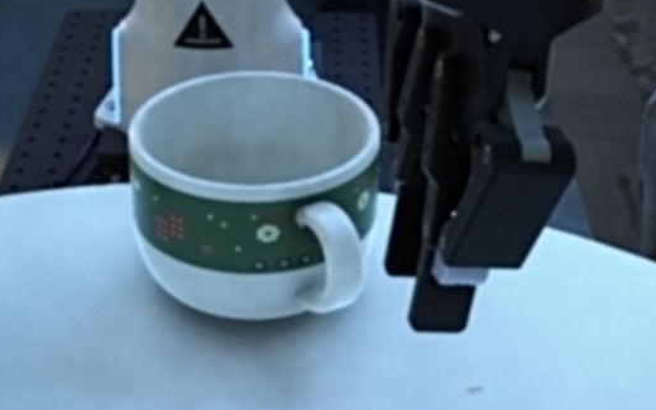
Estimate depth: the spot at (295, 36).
102.4 cm
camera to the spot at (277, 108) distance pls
70.5 cm
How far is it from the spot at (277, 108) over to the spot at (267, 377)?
15.3 cm
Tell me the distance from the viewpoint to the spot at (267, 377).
62.1 cm
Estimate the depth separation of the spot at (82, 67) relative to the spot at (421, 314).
75.9 cm
